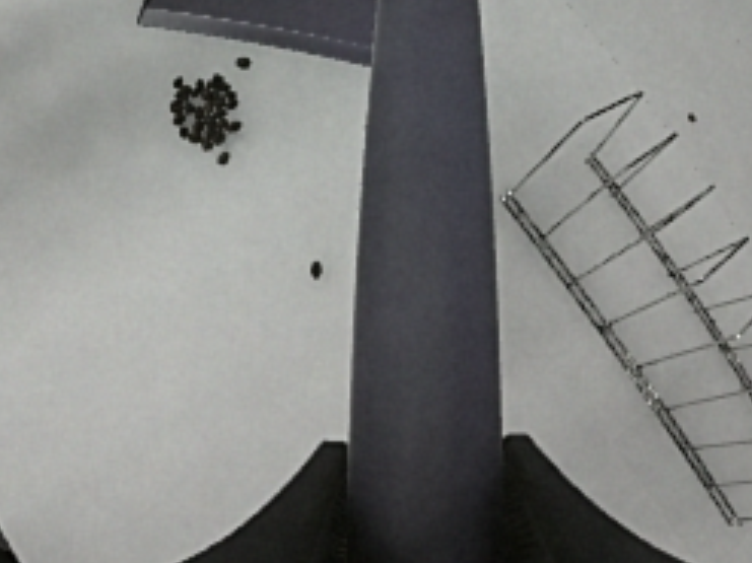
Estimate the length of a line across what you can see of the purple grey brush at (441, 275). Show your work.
Real size: about 2.7 cm
Edges: (356, 275), (495, 275)
Size in pixels = 495 - 356 = 139 px
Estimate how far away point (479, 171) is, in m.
0.120
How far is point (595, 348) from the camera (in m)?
0.396
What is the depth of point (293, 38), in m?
0.393
